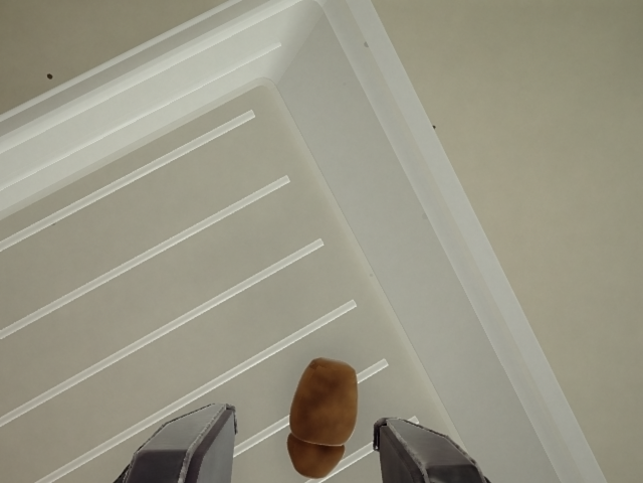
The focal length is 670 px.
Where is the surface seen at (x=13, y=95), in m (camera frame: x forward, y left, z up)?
(0.111, 0.051, 0.024)

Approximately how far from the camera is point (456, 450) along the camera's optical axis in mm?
81

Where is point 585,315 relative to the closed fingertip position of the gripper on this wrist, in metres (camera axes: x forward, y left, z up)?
(0.028, -0.055, 0.016)

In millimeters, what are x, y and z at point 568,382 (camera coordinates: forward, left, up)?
(133, -49, -28)

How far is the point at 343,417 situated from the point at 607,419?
0.192ft

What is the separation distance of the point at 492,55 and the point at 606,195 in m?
0.036

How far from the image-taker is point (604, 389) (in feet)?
0.443

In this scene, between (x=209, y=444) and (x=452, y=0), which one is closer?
(x=209, y=444)

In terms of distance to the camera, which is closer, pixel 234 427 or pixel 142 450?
pixel 142 450

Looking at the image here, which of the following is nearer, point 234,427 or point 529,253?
point 234,427

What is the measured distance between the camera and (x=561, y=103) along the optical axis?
0.422ft

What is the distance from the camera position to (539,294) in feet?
0.429

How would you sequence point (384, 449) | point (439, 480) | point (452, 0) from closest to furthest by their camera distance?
point (439, 480) < point (384, 449) < point (452, 0)

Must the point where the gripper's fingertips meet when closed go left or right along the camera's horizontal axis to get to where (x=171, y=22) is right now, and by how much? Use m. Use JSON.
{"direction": "left", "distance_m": 0.023}

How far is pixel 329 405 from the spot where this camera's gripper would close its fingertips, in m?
0.009

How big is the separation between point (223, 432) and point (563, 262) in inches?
2.97

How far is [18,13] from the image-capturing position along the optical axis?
0.362 feet

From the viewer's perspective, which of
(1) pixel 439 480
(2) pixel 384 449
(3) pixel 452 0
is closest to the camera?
(1) pixel 439 480

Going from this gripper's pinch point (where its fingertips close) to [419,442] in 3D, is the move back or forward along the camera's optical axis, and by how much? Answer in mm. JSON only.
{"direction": "back", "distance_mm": 19}

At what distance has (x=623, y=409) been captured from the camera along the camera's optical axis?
13.6 cm

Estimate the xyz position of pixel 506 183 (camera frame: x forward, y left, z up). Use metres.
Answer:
(0.128, -0.035, 0.011)

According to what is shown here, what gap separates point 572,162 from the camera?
0.130m

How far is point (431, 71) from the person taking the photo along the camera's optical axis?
124 millimetres

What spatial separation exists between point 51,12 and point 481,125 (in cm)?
7.8

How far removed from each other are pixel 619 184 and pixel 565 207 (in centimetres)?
1.2

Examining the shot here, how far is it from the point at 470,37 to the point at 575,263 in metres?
0.048

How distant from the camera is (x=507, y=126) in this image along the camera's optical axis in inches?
5.00
